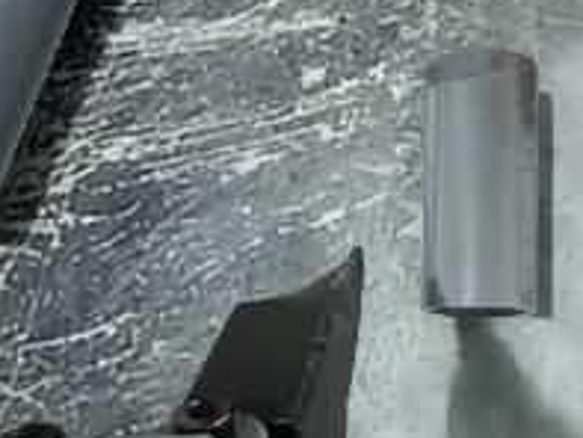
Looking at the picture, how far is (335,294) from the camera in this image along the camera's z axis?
0.102 meters

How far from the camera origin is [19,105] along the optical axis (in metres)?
0.192

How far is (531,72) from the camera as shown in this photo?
0.168m

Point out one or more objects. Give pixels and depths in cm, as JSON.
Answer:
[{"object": "short grey straight pipe", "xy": [472, 99], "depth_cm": 16.4}]

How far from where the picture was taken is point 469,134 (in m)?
0.163

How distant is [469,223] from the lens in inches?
6.24

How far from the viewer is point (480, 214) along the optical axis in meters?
0.158
